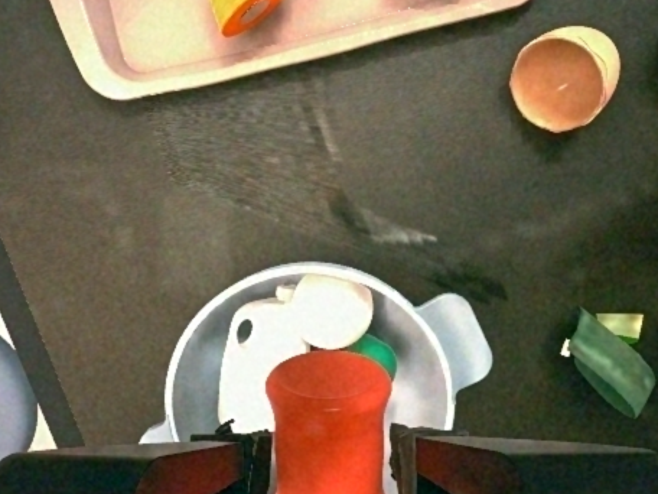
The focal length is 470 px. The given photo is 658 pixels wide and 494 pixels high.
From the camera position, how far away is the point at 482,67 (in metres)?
0.228

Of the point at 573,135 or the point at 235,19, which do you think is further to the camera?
the point at 573,135

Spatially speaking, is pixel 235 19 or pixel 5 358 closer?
pixel 235 19

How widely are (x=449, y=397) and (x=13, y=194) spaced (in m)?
0.234

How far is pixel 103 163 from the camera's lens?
0.238 m

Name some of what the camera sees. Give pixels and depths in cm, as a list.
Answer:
- egg shell (553, 84): 22.7 cm
- white toy egg (339, 322): 19.9 cm

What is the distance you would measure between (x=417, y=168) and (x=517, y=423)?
147mm

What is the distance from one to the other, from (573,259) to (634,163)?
0.179ft

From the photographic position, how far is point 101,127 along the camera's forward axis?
23.5 cm

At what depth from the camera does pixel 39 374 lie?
253 mm

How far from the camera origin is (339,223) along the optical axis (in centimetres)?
23.9

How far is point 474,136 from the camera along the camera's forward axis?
232 mm

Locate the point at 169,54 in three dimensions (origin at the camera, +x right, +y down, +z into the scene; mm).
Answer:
(-77, -93, 228)

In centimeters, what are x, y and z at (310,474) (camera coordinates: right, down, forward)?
(-0.4, 5.3, 10.8)

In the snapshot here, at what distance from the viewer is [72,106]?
0.234 meters

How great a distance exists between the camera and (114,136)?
0.774 feet

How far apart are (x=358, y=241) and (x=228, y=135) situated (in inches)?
3.32

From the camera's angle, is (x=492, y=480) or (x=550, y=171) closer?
(x=492, y=480)
